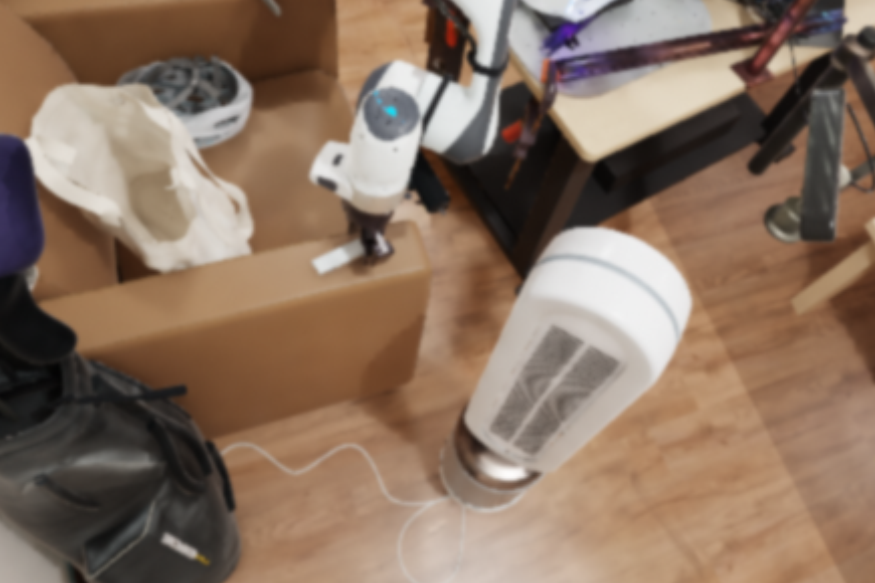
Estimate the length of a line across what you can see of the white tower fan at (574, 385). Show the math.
Actual size ≈ 19.7 cm
Edges: (496, 345), (623, 410)
Size in pixels = √((623 − 496)² + (410 − 345)²) = 143 px
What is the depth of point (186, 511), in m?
1.30
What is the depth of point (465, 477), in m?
1.51
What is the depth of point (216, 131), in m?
1.40
